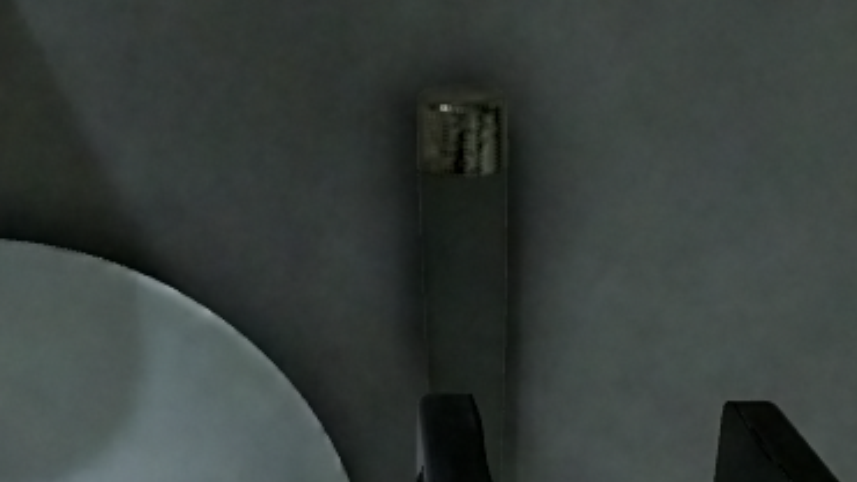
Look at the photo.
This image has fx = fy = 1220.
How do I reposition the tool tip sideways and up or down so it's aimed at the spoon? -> Left 0.6 in and up 0.4 in.
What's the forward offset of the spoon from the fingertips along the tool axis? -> 2.3 in.
